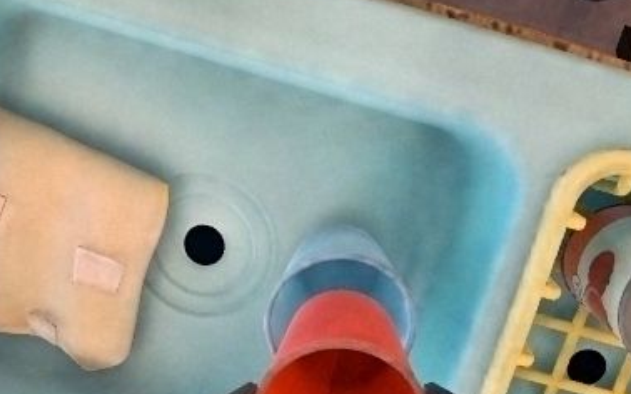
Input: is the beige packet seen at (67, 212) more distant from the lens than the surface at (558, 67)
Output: Yes
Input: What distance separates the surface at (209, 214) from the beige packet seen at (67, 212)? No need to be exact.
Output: 0.06 metres
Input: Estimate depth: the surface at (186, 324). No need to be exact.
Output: 0.29 metres
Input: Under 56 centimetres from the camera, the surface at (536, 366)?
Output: Yes
